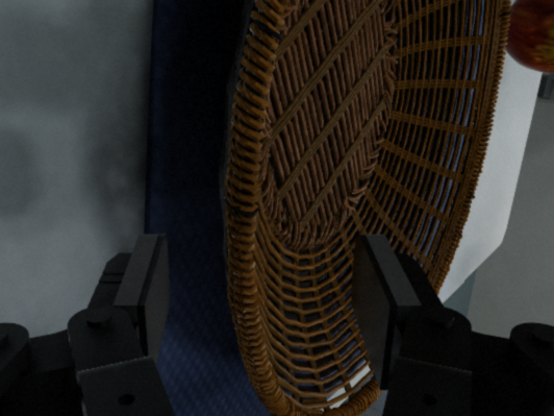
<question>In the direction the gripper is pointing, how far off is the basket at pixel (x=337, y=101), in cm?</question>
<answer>The basket: 16.2 cm.</answer>
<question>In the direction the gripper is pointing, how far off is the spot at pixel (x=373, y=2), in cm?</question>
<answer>The spot at pixel (x=373, y=2): 18.5 cm.</answer>
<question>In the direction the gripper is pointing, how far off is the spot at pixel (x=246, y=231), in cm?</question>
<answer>The spot at pixel (x=246, y=231): 1.2 cm.</answer>
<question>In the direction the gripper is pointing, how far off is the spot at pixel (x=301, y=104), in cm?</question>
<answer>The spot at pixel (x=301, y=104): 13.4 cm.</answer>
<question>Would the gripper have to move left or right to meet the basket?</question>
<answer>Right!</answer>
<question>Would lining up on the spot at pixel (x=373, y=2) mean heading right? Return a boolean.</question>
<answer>True</answer>
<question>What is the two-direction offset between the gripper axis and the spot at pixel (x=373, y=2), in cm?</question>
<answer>It's 6.1 cm right and 5.0 cm up.</answer>
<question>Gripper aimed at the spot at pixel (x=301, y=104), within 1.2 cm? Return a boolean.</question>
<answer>False</answer>
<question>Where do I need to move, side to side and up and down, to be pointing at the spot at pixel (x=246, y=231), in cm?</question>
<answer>I'd say 0.4 cm left and 0.6 cm up.</answer>
